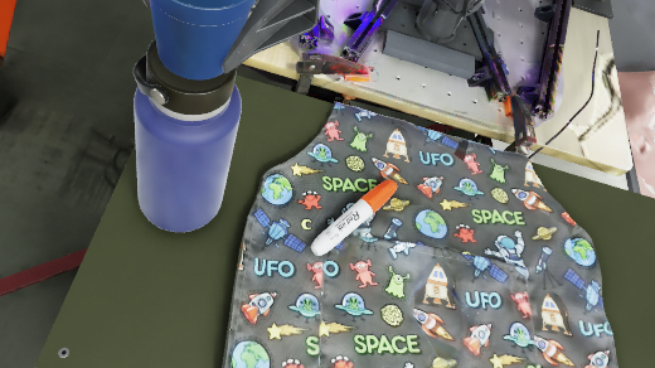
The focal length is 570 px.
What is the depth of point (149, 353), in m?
0.538
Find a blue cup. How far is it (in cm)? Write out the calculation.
Position in the image: (214, 10)
Endpoints: (150, 3), (254, 3)
Apparent span = 254 - 150 = 104 px
Real span ~ 6.6 cm
Distance from the camera = focal length * real span / apparent span = 570 * 6.6 / 104 = 36.2 cm
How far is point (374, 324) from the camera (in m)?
0.603
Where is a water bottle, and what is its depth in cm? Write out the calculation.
Position in the image: (190, 173)
Endpoints: (136, 159), (231, 157)
Apparent span = sqrt((231 - 136)**2 + (159 - 157)**2) = 95 px
Real span ~ 8.7 cm
Distance from the camera = focal length * real span / apparent span = 570 * 8.7 / 95 = 52.2 cm
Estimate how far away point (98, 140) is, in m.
1.495
